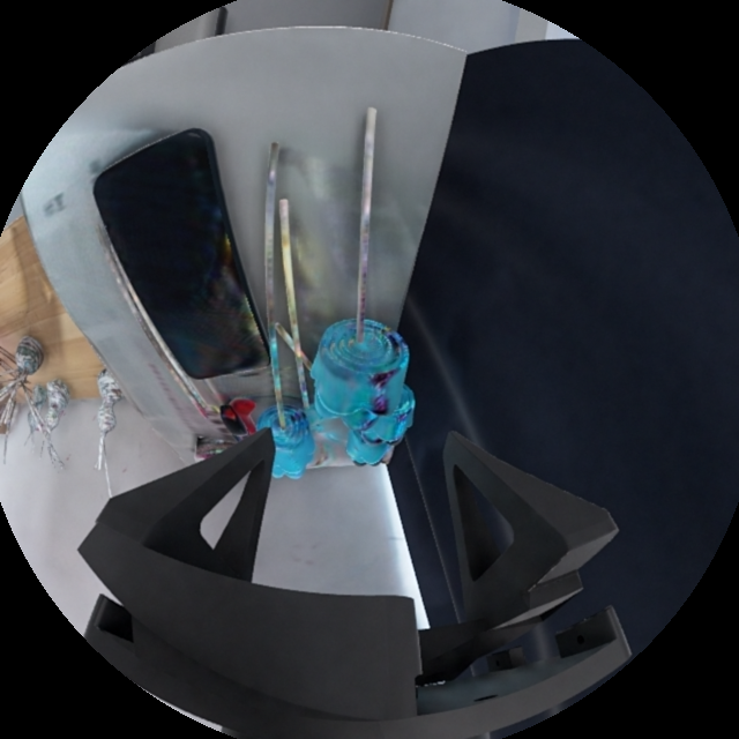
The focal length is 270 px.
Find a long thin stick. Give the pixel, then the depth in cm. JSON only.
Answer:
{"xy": [289, 284], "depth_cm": 14.3}

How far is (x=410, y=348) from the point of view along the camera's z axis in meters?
0.323

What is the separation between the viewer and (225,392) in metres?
0.211

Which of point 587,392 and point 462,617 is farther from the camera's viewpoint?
point 462,617

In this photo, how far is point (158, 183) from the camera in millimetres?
76

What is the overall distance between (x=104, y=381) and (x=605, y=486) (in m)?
0.601

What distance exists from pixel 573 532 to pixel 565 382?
103 mm

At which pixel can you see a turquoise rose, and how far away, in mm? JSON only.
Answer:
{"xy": [363, 352], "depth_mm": 149}

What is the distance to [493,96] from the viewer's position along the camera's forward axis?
0.102 m

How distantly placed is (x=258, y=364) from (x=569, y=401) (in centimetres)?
19.6

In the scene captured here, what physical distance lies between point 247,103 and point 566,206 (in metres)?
0.149

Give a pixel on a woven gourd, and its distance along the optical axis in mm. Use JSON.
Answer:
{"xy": [109, 394], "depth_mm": 306}

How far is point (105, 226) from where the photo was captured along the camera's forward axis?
7.7cm

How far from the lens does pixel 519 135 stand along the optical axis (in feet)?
0.343

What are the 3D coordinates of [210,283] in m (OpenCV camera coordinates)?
(-0.087, -0.047, 0.126)

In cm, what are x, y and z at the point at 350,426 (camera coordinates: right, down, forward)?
(-1.2, 3.5, 16.4)

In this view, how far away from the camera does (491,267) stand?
16.7cm

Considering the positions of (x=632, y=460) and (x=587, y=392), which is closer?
(x=632, y=460)

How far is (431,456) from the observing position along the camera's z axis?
0.258 meters

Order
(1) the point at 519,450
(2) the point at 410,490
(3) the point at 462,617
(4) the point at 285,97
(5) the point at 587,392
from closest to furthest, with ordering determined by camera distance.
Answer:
(4) the point at 285,97 → (5) the point at 587,392 → (1) the point at 519,450 → (3) the point at 462,617 → (2) the point at 410,490
